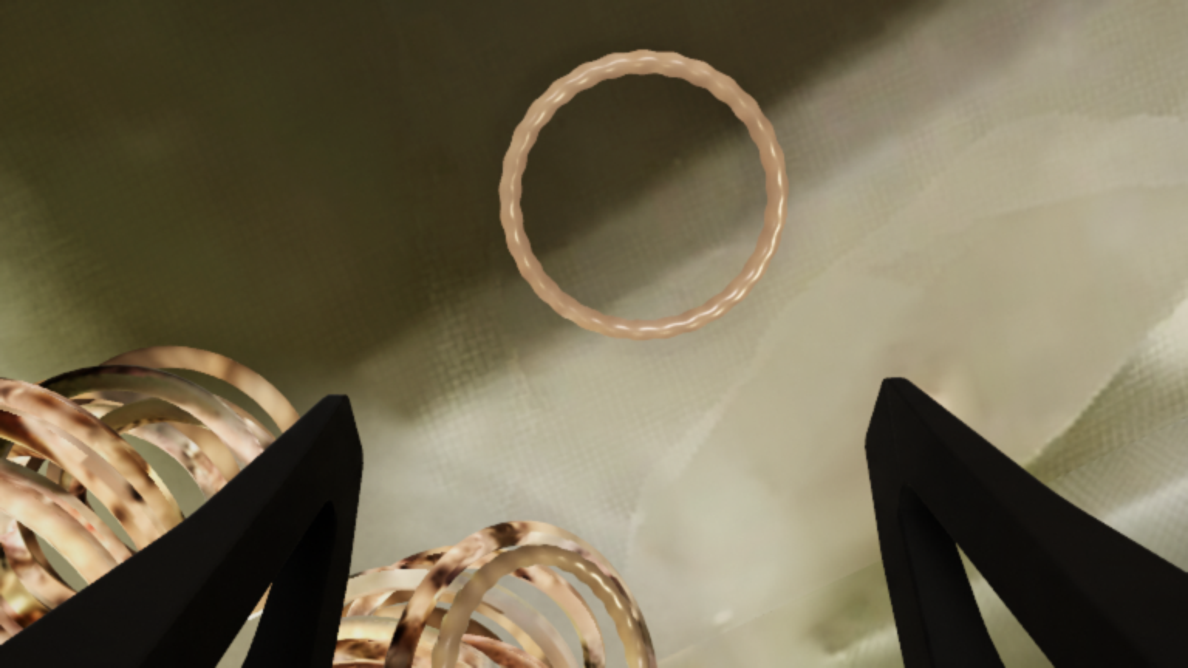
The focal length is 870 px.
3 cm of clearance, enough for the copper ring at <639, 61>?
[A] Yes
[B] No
B

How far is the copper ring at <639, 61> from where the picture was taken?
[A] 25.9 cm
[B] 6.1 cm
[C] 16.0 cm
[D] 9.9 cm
C

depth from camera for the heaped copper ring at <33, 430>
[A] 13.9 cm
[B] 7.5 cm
A

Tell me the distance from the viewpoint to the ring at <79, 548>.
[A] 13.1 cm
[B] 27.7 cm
A

